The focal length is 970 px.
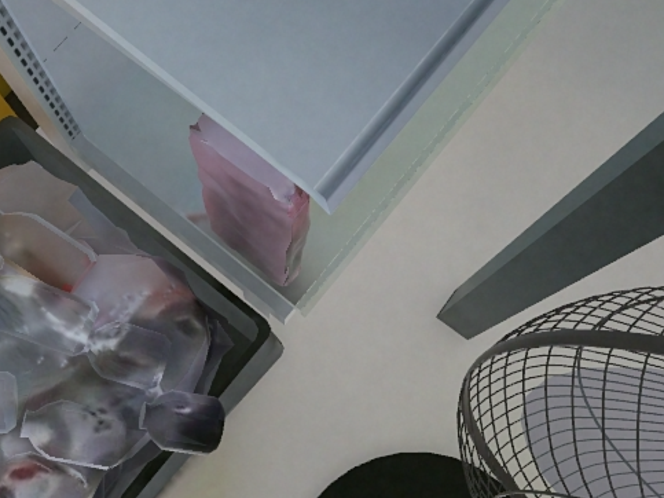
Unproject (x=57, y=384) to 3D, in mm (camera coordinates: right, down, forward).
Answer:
(-290, 143, 1018)

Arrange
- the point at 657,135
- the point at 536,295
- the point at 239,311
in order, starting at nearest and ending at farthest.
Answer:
the point at 657,135 → the point at 536,295 → the point at 239,311

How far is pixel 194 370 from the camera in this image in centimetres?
105.6

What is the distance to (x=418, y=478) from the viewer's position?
1260mm

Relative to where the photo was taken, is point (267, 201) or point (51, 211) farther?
point (51, 211)

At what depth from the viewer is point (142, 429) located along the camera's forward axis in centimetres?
100.9

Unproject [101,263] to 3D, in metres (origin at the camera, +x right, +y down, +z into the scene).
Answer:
(-0.248, 0.016, 1.037)

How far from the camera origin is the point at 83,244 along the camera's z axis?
3.393 ft

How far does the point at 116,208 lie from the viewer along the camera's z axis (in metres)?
1.09

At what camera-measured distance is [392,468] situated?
1.26 meters

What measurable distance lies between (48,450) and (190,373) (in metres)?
0.17

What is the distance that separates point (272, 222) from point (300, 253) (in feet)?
0.58

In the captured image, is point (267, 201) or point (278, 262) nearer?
point (267, 201)

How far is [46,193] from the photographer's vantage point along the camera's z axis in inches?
41.87

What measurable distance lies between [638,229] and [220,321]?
1.973 ft

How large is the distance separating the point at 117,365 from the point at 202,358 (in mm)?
109

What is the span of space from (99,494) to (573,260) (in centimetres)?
59.6

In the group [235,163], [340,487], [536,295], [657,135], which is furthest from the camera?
[340,487]

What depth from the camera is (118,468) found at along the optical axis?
3.624 feet

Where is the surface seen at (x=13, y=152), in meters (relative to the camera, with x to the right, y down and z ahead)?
(-0.380, -0.115, 1.154)

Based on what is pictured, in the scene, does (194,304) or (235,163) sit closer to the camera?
(235,163)

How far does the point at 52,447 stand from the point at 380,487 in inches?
18.11

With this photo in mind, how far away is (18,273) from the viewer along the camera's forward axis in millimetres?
1035
